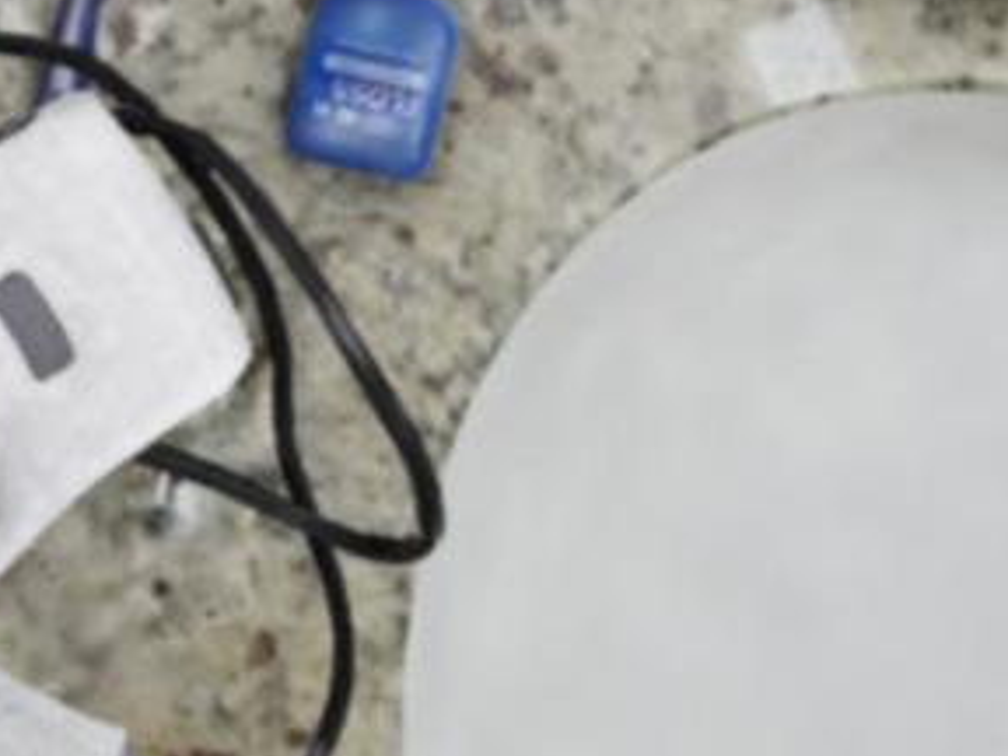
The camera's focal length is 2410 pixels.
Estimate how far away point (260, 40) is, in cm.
69.2
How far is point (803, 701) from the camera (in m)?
0.792
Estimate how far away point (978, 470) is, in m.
0.809
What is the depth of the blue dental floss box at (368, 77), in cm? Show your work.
True size ≈ 4.2 cm
Edges: (301, 60), (447, 97)
Size in pixels = √((447 − 301)² + (97 − 60)²) = 151 px
Depth = focal length × true size / size in pixels = 2410 × 4.2 / 151 = 67.0 cm
